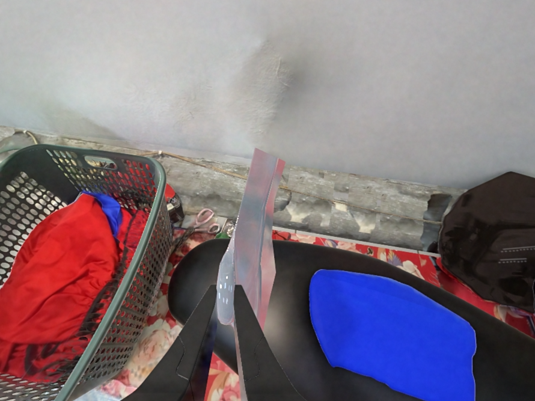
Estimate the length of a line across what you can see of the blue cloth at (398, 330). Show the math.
True size: about 17.9 cm
Edge pixels: (379, 381), (414, 288)
Size in pixels = sqrt((414 - 379)^2 + (381 - 288)^2) = 99 px
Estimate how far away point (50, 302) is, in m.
0.59
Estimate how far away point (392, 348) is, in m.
0.39
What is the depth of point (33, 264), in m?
0.64
